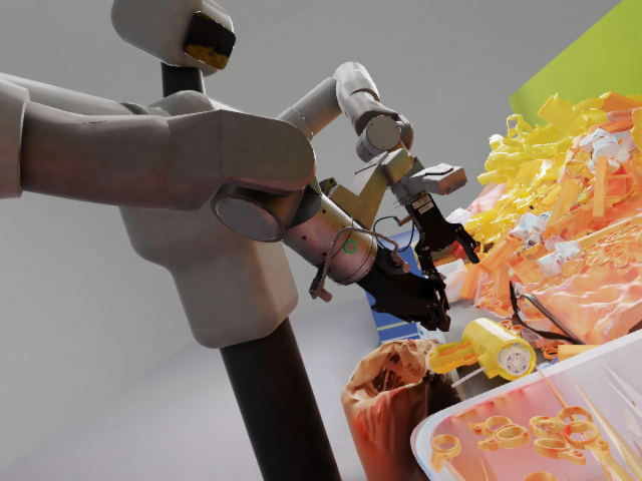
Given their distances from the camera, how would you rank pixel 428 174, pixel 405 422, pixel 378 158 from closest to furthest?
pixel 378 158 < pixel 428 174 < pixel 405 422

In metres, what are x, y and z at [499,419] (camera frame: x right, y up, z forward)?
(0.155, -0.156, 0.355)

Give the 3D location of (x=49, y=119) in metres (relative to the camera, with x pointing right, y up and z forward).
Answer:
(-0.168, 0.075, 0.252)

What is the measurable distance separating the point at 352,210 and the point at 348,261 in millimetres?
51

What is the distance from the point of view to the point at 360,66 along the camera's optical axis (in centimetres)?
93.7

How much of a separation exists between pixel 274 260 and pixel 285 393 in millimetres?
218

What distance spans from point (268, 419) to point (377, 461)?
0.55 meters

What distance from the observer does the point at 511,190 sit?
1426 mm

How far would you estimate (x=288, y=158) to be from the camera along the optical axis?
0.989 ft

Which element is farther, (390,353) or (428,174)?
(390,353)

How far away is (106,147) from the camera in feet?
0.87

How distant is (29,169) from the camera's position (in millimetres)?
248

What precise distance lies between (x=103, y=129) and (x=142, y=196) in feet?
0.16

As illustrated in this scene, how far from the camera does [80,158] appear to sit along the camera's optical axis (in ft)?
0.85

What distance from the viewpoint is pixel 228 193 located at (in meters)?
0.31

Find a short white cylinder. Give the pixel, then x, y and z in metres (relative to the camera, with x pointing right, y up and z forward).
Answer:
[549,267], at (0.378, -0.044, 0.675)

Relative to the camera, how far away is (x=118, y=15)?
2.022 feet

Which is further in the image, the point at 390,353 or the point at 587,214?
the point at 390,353
